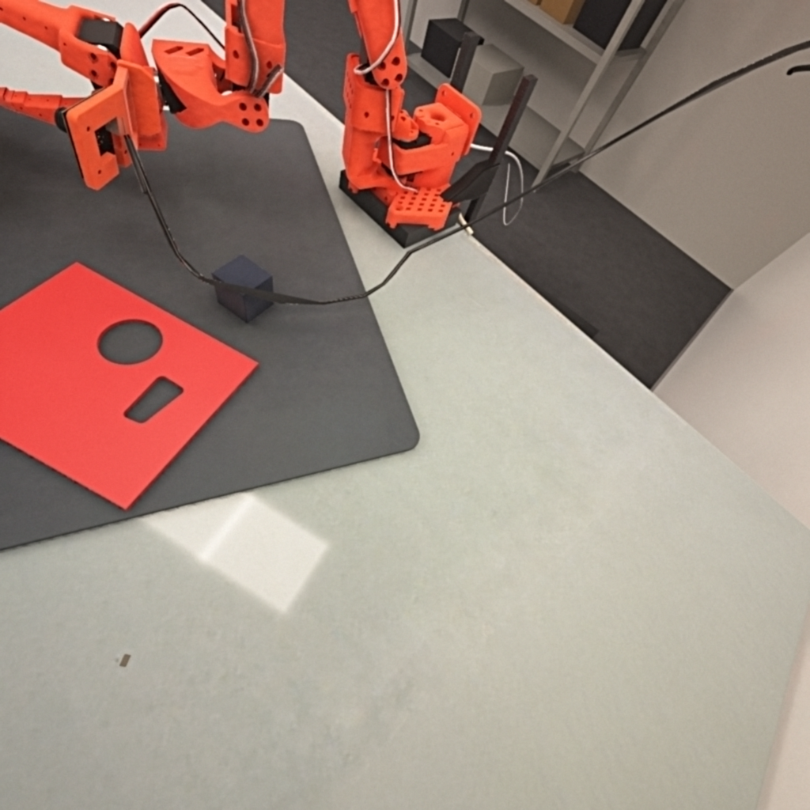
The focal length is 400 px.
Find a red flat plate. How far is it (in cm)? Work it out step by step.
Position in the image: (47, 388)
Edges: (54, 468), (149, 303)
Apparent size = sqrt((149 - 54)^2 + (468 - 303)^2) = 190 px
Physical size ≈ 12.4 cm
Depth = focal length * physical size / apparent size = 400 * 12.4 / 190 = 26.1 cm
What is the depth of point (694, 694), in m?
0.254
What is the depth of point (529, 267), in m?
1.659
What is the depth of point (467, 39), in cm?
36.3
